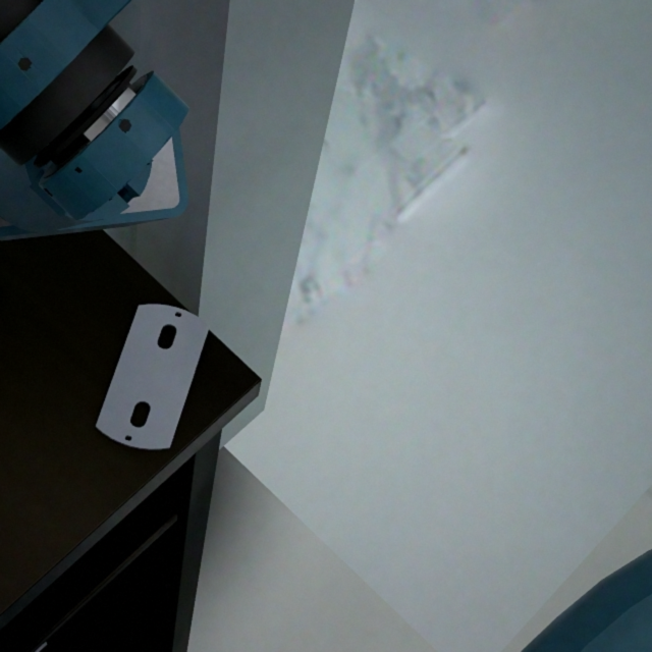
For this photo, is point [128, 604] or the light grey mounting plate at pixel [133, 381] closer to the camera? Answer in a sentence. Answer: The nearer one is the light grey mounting plate at pixel [133, 381].
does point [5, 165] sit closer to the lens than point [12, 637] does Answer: yes
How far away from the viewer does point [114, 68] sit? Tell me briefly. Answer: Roughly 47.5 centimetres from the viewpoint.
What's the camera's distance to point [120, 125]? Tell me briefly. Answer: 47.4 centimetres.
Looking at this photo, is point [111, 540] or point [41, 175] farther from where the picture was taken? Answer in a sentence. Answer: My answer is point [111, 540].
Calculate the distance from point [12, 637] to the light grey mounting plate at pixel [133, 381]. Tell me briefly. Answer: Somewhere around 28.4 centimetres.
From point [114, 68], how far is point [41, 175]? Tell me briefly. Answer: Just about 6.8 centimetres.
